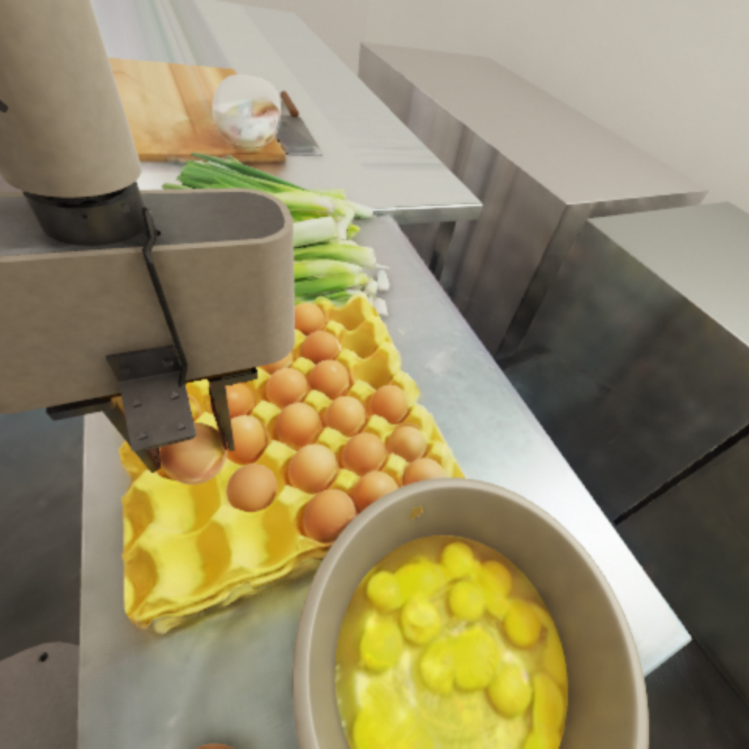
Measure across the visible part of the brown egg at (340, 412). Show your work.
Actual size: about 4.1 cm
Edges: (327, 406), (364, 424)
Apparent size = sqrt((364 - 327)^2 + (424 - 406)^2) = 41 px
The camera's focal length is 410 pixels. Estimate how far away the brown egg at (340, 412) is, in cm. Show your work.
Distance = focal length * actual size / apparent size = 410 * 4.1 / 41 = 41.0 cm
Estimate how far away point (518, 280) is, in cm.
126.3
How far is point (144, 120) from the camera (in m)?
0.836
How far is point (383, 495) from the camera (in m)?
0.364
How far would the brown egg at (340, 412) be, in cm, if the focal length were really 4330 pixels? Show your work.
Distance = focal length * actual size / apparent size = 4330 * 4.1 / 41 = 433.0 cm
